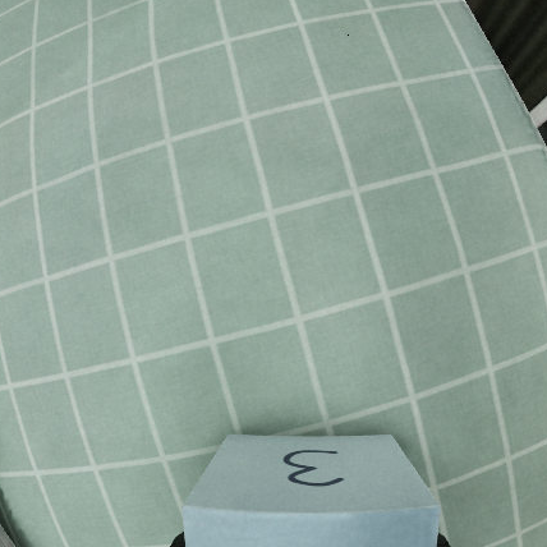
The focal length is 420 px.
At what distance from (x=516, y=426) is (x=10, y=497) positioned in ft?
0.86

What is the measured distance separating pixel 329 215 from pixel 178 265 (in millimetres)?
69

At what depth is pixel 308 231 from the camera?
178 mm

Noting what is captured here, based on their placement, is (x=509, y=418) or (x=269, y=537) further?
(x=509, y=418)

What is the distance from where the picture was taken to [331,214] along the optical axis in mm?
178

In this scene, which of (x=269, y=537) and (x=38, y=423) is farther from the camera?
(x=38, y=423)

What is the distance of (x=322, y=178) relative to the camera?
0.18 m

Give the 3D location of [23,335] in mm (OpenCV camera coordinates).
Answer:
(-125, 32, 185)

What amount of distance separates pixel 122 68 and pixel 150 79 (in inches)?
0.78

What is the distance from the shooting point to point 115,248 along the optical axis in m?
0.18

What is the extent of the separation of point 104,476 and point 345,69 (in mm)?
227

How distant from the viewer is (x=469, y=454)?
16.5cm

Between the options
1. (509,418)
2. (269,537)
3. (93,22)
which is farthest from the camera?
(93,22)

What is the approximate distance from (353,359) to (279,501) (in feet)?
0.26

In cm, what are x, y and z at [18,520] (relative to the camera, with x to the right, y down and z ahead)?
(-14.5, 13.9, 17.9)

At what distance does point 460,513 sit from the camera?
0.16 meters

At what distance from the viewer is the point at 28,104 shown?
195mm

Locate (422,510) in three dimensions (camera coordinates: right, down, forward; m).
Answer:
(0.038, 0.064, 0.095)

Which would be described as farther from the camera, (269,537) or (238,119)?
(238,119)

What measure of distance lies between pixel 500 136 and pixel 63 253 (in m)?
0.22

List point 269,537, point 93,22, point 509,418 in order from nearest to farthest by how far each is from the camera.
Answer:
point 269,537, point 509,418, point 93,22

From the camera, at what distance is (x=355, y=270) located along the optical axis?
0.574ft

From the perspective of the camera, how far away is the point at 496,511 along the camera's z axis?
0.16m
